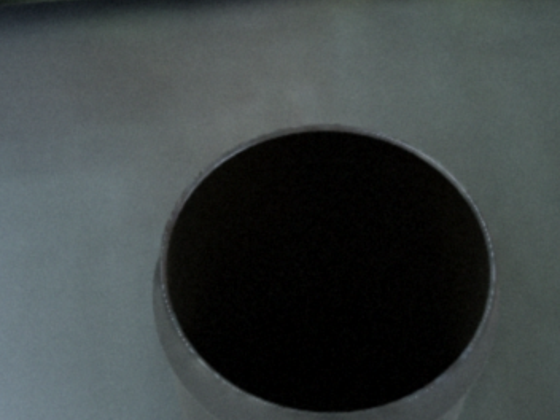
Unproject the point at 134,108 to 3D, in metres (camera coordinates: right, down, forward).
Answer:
(-0.029, -0.020, 0.611)

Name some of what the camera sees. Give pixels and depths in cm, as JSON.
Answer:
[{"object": "metal cup", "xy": [288, 331], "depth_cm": 56.5}]

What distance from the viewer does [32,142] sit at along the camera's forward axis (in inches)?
23.88

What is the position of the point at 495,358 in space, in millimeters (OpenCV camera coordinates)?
(41, 28, 584)

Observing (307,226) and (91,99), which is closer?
(307,226)

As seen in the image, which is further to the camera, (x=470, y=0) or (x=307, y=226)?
(x=470, y=0)

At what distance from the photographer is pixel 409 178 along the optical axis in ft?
1.711

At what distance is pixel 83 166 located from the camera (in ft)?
1.982

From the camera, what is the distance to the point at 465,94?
2.016 feet

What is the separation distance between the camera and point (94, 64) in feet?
2.022

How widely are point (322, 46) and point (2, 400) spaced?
0.328 ft

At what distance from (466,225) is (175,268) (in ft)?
0.161

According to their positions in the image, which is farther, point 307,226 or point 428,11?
point 428,11

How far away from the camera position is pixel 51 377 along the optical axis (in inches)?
22.84

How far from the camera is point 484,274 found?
0.511 meters

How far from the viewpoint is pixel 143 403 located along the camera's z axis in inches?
22.75

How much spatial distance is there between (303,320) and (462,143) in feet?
0.212
